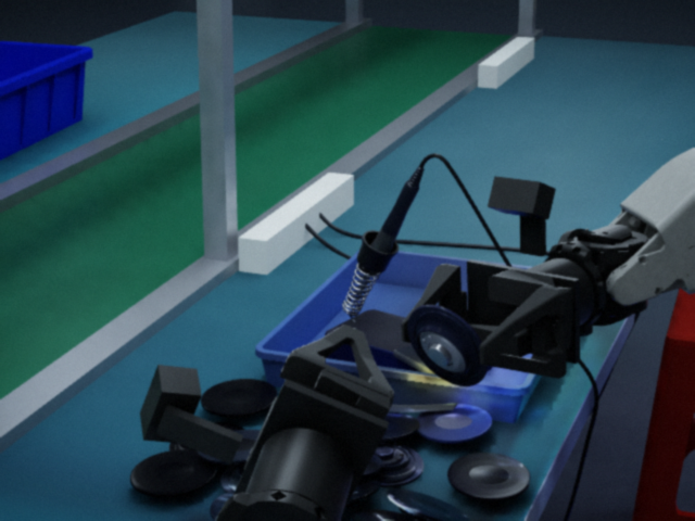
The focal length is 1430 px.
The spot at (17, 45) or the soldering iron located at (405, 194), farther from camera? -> the spot at (17, 45)
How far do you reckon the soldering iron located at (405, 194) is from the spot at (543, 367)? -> 0.37 metres
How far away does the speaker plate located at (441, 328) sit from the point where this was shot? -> 1.02 metres
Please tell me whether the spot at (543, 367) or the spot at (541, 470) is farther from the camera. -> the spot at (541, 470)
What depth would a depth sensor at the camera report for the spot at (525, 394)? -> 1.29 metres
